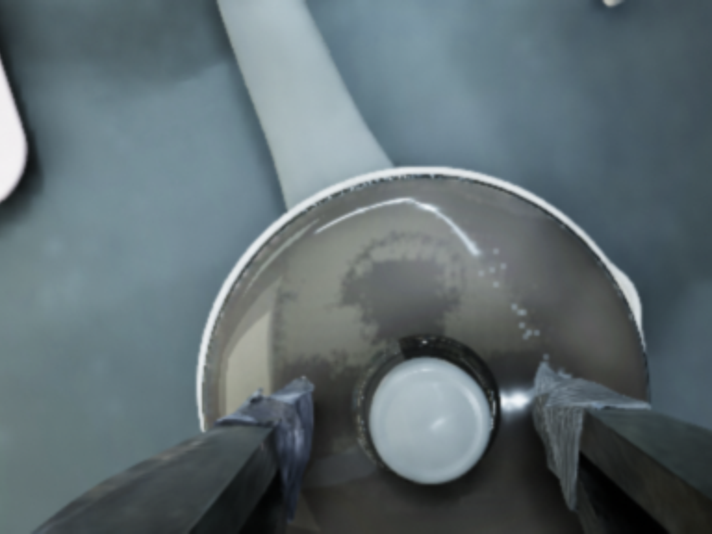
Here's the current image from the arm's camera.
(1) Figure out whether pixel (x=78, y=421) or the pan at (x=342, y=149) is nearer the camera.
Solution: The pan at (x=342, y=149).
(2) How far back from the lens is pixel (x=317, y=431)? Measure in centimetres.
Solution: Approximately 15.4 centimetres.
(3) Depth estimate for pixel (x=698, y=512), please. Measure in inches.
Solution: Approximately 3.1 inches.
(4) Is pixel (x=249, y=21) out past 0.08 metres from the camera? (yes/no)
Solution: Yes.
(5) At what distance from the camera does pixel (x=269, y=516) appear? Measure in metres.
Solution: Approximately 0.120 metres.
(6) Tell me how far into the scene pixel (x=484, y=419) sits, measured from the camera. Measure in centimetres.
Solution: Approximately 13.6 centimetres.
